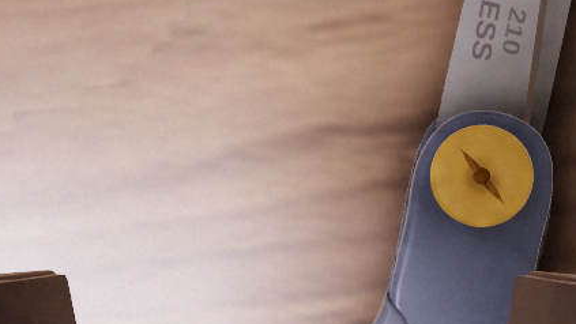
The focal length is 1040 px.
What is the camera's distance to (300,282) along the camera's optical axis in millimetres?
179

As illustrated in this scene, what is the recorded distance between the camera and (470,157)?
0.531 feet

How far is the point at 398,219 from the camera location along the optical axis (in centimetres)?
17.7

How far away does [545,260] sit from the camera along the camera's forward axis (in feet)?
0.576

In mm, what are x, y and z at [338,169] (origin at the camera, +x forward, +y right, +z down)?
(178, 9, 1)

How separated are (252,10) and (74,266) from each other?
0.054 meters

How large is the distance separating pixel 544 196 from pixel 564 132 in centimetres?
1.7

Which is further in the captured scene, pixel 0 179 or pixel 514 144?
pixel 0 179

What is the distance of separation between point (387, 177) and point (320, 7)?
0.031m

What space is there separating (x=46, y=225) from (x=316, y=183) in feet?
0.157

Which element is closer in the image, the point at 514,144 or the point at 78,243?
the point at 514,144

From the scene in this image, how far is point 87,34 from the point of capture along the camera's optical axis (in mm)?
181

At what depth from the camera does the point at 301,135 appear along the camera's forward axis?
178mm

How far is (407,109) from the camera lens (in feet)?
0.579

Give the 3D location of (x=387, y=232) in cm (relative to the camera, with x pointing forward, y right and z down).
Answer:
(17.8, 1.7, 1.2)

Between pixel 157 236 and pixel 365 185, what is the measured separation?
37 millimetres

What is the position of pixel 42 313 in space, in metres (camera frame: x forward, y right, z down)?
(0.107, -0.025, 0.016)

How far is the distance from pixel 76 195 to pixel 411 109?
6.0cm

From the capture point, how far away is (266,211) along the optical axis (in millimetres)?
179

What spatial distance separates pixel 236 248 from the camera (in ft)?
0.591
